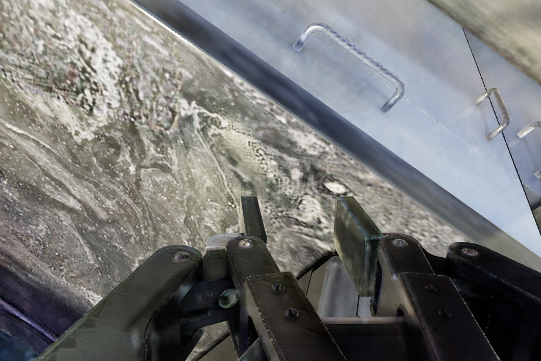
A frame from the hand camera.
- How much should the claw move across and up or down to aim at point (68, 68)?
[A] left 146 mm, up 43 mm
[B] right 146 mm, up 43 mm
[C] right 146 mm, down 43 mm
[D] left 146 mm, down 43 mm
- A
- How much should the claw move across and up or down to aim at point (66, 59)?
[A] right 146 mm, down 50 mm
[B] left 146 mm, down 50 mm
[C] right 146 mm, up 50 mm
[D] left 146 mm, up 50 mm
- D
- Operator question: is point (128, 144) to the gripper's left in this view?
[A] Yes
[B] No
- A
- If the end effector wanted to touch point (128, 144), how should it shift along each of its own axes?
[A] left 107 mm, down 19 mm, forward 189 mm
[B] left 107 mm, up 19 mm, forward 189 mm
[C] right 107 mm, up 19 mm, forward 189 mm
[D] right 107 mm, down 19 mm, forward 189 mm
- A
